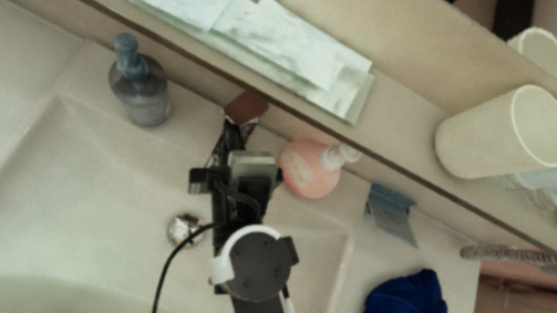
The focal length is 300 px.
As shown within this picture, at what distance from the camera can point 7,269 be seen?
1.509ft

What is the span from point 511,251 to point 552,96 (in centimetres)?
38.8

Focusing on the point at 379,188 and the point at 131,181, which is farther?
the point at 379,188

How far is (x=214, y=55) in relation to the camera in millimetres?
295

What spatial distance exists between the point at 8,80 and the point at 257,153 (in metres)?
0.517

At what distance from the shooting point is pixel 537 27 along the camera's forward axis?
0.242 m

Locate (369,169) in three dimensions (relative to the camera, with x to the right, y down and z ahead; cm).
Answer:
(18.3, 2.7, 60.4)

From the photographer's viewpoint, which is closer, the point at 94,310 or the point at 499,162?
the point at 499,162

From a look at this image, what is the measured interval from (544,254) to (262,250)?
1.740 ft

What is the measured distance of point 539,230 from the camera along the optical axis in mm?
384

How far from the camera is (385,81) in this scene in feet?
1.174

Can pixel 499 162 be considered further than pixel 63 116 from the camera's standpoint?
No

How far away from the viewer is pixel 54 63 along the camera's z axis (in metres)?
0.541

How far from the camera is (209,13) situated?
282mm

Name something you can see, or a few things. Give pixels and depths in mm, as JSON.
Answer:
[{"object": "grey pump bottle", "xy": [154, 105], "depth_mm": 421}, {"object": "flat packets", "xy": [317, 61], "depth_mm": 304}, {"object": "white cup", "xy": [511, 121], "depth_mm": 270}, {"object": "blue-grey open box", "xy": [403, 200], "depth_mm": 648}, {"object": "pink soap pump bottle", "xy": [292, 165], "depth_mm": 498}]

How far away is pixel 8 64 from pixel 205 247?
473mm

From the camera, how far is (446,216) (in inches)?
26.44

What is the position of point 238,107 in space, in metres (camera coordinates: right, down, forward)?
(-0.050, -0.062, 0.379)
